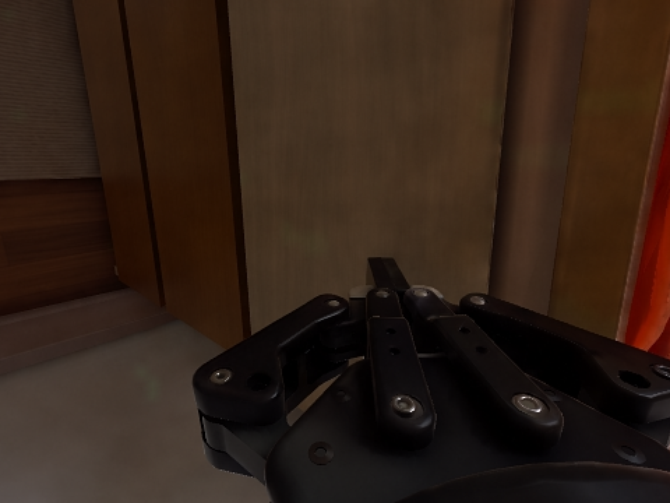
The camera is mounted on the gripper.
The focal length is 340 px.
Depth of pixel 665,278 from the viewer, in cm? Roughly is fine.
Approximately 14 cm.

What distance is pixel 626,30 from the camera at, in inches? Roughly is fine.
Approximately 5 in.

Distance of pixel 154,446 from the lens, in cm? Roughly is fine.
Approximately 32 cm.

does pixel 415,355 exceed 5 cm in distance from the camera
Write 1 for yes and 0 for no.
1

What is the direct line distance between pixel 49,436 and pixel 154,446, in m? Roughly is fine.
Approximately 0.11 m.

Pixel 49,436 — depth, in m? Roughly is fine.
Approximately 0.33 m.

